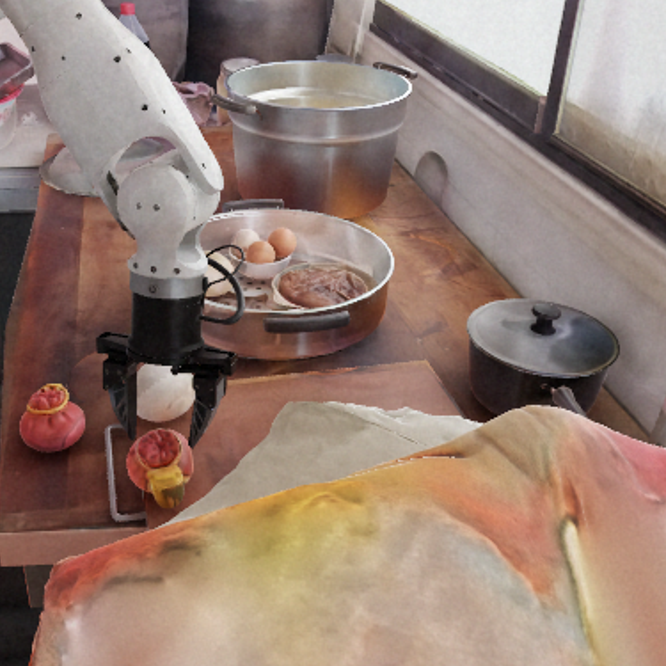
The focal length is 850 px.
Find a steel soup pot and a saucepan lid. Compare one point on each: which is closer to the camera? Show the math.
Steel soup pot: at (292, 153), depth ≈ 152.8 cm
Saucepan lid: at (565, 329), depth ≈ 106.9 cm
Depths: 106.9 < 152.8
Answer: saucepan lid
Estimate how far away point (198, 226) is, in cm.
86.0
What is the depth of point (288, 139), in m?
1.51
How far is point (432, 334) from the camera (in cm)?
124.7
